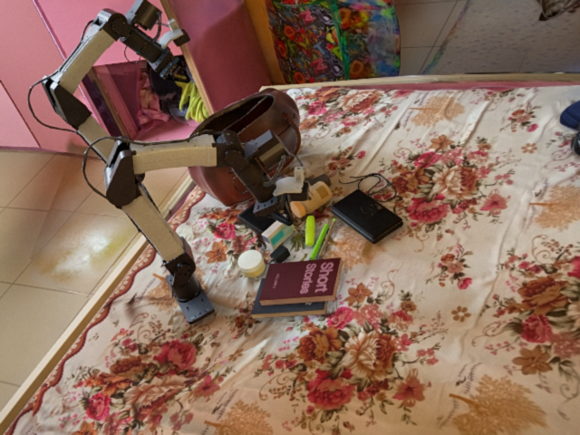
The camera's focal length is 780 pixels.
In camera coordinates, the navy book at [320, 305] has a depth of 176 cm.
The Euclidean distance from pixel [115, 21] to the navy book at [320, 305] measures 89 cm.
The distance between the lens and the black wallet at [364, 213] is 192 cm.
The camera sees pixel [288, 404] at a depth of 156 cm.
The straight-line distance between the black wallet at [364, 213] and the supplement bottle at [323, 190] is 15 cm.
